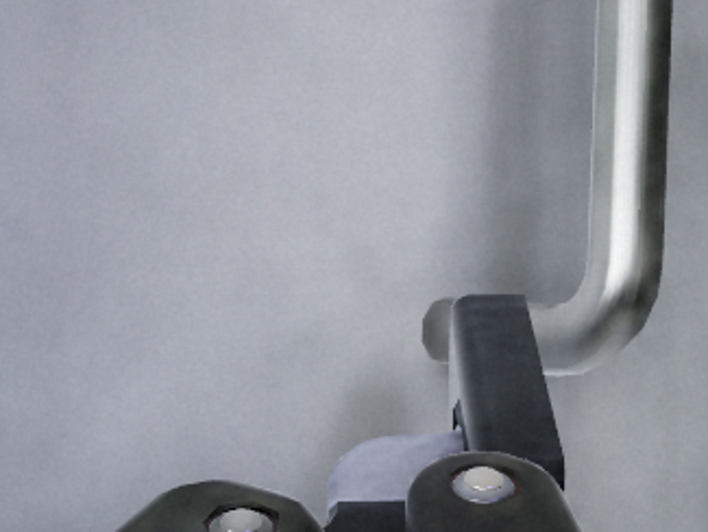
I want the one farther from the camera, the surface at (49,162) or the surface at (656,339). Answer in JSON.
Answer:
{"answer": "surface at (656,339)"}
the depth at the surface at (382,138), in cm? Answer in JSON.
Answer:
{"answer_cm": 18.8}
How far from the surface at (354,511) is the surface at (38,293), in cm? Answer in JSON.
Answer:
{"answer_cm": 4.1}
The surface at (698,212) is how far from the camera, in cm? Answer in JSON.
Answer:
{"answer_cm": 23.4}
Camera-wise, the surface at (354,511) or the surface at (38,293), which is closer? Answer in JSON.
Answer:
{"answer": "surface at (354,511)"}
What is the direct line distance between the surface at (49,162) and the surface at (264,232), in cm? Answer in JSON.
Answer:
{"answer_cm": 2.8}
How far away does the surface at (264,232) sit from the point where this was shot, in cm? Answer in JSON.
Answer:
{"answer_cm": 17.5}
